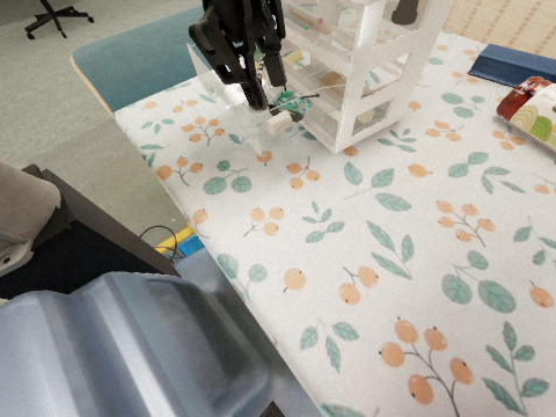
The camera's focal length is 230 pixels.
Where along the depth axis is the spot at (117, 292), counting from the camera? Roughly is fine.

33 cm.

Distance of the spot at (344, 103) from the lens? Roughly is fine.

30 cm.

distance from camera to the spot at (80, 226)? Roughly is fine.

35 cm.

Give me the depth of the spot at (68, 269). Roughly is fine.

38 cm.

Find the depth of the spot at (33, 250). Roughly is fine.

31 cm.

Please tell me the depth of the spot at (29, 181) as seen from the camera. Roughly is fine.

33 cm.

